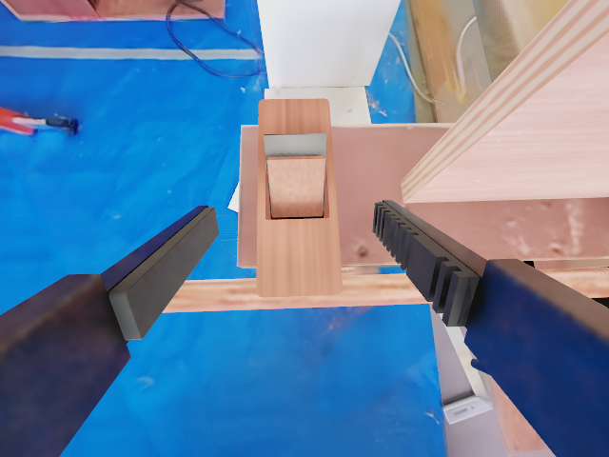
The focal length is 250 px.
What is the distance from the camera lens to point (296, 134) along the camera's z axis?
0.117 metres

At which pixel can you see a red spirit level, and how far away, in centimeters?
(9, 125), 71.6 centimeters

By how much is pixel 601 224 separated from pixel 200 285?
0.821ft

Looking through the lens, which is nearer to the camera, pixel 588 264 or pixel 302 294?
pixel 302 294

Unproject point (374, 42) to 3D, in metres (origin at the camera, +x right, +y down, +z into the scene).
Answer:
(0.211, -0.563, 0.743)

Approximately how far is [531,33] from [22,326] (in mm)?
429

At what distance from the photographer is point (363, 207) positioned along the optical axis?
155 millimetres

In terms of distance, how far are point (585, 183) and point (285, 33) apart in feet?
2.630

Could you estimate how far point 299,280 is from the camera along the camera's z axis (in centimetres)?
11.5

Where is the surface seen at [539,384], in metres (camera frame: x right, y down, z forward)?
(0.034, 0.022, 0.035)

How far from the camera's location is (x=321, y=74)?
0.844 meters

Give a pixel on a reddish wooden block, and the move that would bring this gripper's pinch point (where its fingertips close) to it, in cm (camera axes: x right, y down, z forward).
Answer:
[295, 179], offset (-0.1, -2.1, 2.6)

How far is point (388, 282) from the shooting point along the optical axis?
14.3 cm

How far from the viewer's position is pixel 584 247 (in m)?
0.151

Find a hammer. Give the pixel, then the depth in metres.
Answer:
(71, 133), 0.804 metres

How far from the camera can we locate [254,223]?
0.494 feet

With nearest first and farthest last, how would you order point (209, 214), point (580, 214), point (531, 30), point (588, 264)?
1. point (209, 214)
2. point (580, 214)
3. point (588, 264)
4. point (531, 30)

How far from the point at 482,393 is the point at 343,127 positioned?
2.824 feet

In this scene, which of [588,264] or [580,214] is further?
[588,264]

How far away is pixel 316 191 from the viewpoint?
0.127 metres
